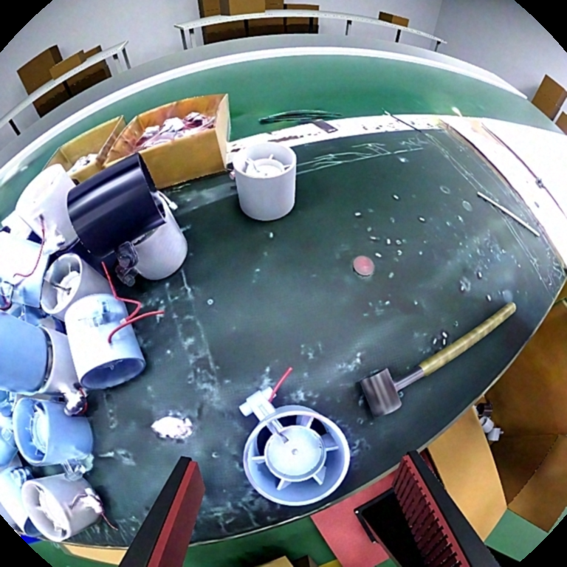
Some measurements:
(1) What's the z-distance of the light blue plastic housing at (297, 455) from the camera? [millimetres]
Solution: The range from the camera to the light blue plastic housing at (297, 455) is 126 millimetres.
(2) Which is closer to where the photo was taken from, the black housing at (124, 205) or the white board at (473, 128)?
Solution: Out of the black housing at (124, 205) and the white board at (473, 128), closest to the camera is the black housing.
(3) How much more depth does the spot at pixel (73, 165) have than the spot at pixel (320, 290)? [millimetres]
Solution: The depth of the spot at pixel (73, 165) minus the depth of the spot at pixel (320, 290) comes out to 100 millimetres.
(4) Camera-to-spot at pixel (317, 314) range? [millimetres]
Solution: From the viewpoint of this photo, the spot at pixel (317, 314) is 200 millimetres away.
